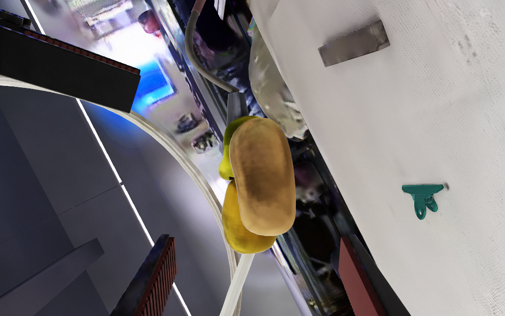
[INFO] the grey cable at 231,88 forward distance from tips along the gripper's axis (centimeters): 9
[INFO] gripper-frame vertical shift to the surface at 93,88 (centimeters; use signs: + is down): -8
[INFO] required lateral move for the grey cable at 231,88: left
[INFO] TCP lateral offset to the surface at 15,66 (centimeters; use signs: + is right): -12
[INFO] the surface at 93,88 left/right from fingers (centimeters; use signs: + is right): -9
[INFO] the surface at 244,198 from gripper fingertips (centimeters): 4
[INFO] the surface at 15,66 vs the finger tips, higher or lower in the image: higher
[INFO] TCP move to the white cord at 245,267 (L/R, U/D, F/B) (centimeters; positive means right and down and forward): [-1, 5, 5]
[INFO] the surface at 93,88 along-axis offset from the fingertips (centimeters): 2
